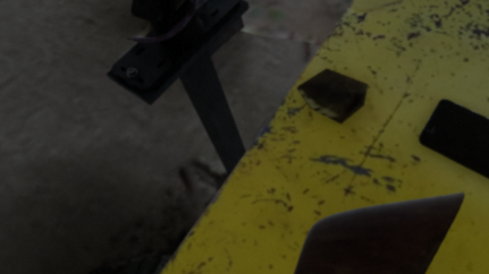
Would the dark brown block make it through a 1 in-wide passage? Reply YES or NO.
NO

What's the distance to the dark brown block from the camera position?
around 20.1 in

